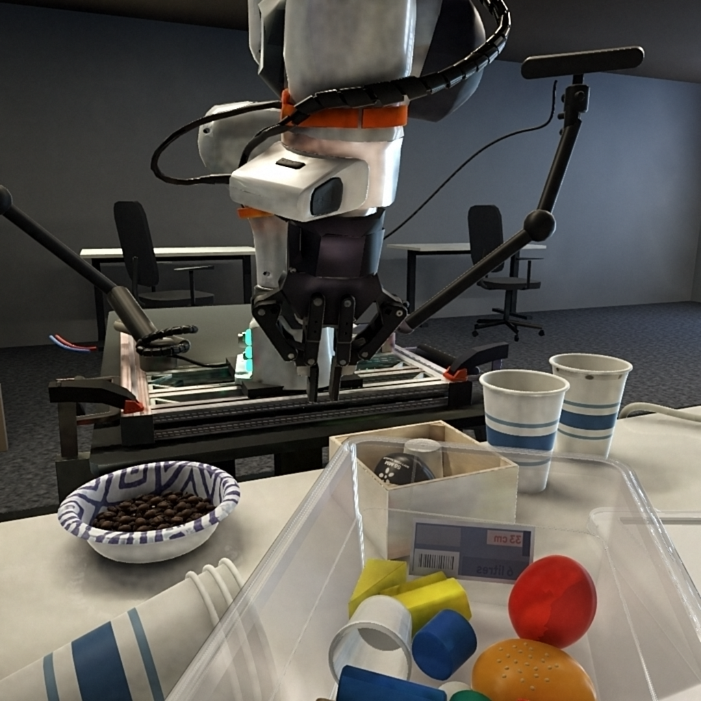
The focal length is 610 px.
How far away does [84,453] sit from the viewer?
79.5cm

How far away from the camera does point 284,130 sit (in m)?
0.412

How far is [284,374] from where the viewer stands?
0.853 meters

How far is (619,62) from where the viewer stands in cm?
89.0

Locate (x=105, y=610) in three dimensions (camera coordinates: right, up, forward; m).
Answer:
(-0.178, -0.189, 0.441)

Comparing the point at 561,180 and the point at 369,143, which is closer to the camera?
the point at 369,143

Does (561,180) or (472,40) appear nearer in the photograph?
(472,40)

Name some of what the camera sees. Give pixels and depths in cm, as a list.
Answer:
- blue cylinder [439,663]: 36.6 cm
- red round toy [567,610]: 36.9 cm
- patterned paper bowl [215,485]: 57.8 cm

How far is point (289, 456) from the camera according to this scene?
2.994ft

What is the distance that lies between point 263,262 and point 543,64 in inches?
20.94

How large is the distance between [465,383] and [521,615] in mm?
558

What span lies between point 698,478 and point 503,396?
0.843 ft

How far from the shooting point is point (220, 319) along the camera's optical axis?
1.668m

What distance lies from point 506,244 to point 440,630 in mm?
692

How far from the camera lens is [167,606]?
31.7 centimetres

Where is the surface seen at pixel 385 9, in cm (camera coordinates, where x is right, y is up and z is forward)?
(2.1, 20.9, 37.2)

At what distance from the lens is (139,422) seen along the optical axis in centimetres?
76.7

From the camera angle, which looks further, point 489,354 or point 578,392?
point 489,354
